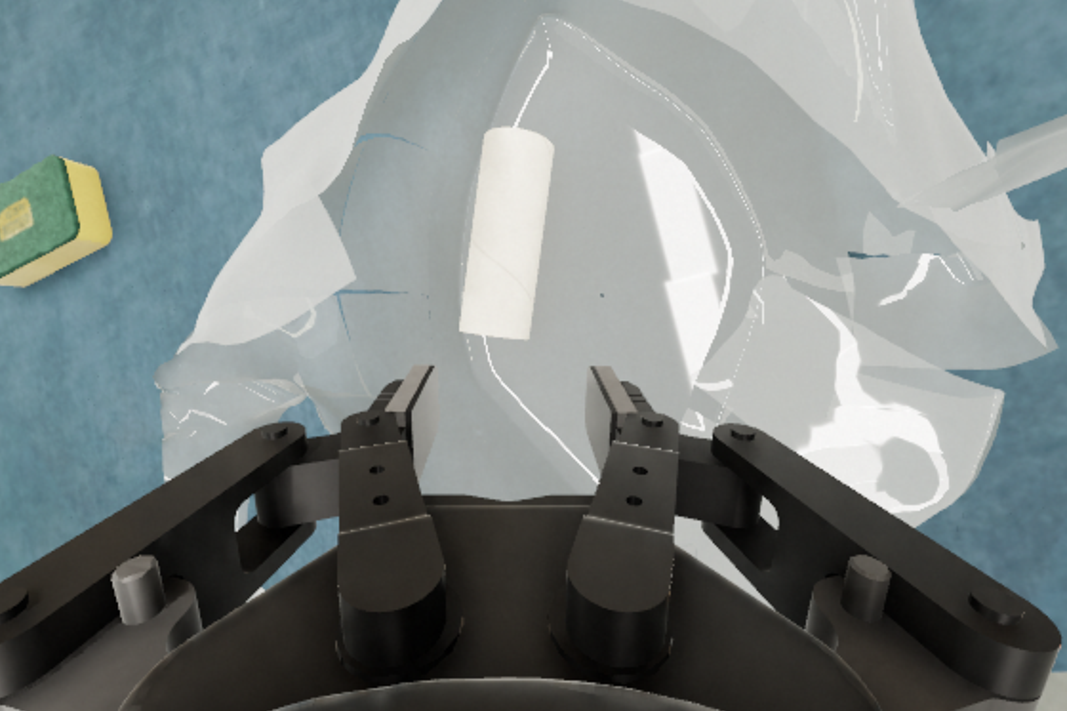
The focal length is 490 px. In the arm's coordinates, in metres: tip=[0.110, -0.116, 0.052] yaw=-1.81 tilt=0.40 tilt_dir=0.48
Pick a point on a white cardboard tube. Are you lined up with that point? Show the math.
White cardboard tube: at (523, 216)
Where the gripper would land: (577, 372)
Gap right in the image ≈ -0.024 m
Gap up in the image ≈ 0.084 m
Image right, in the arm's axes = (cos(yaw), sin(yaw)) = (cos(-1.81), sin(-1.81)) = (-0.237, -0.972)
Image up, in the arm's axes = (-sin(yaw), cos(yaw)) = (0.972, -0.237)
Move = gap right · image right + gap up · image up = -0.024 · (-0.237, -0.972) + 0.084 · (0.972, -0.237) = (0.087, 0.003) m
New position = tip + move = (0.110, -0.116) + (0.087, 0.003) = (0.197, -0.113) m
Length of the move = √(0.087² + 0.003²) = 0.087 m
Lined up (within 0.02 m)? 0.087 ≥ 0.02, so no
